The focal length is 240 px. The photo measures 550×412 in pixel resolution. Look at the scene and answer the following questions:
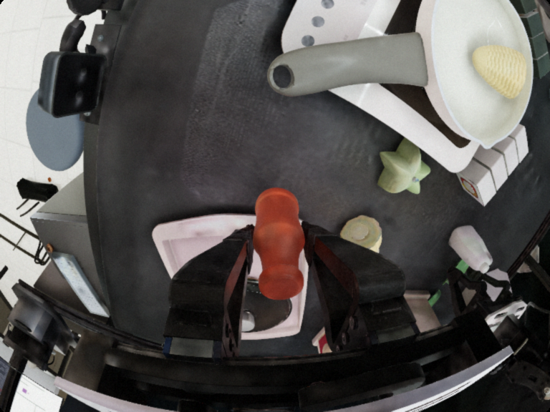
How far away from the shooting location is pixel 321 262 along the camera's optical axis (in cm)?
12.5

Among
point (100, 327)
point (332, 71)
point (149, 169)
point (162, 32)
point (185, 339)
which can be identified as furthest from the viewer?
point (100, 327)

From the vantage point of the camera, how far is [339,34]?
109 millimetres

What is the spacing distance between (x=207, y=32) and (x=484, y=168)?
0.26 metres

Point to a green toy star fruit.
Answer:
[403,173]

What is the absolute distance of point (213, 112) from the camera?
0.521ft

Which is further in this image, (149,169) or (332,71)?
(149,169)

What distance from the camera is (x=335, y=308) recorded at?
0.339 ft

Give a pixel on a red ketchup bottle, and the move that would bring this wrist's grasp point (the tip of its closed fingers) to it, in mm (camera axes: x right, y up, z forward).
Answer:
[283,223], offset (3, 4, -25)

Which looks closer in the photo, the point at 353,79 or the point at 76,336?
the point at 353,79

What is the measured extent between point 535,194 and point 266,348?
544 millimetres

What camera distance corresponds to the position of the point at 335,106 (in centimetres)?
16.1

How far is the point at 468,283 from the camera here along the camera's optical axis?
211mm

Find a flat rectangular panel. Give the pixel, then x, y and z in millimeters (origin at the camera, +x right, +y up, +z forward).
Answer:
(79,287), at (-723, -300, 619)

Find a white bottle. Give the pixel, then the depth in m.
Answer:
(468,238), 0.216 m

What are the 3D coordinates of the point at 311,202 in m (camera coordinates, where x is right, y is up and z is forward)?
(0.032, 0.003, 0.204)

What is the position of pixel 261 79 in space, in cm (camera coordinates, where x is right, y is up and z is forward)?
(-0.9, 8.9, 14.9)

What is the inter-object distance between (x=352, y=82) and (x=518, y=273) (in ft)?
1.95

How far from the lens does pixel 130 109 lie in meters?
0.15

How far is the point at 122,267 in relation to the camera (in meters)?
0.24

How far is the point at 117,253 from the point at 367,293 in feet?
0.87
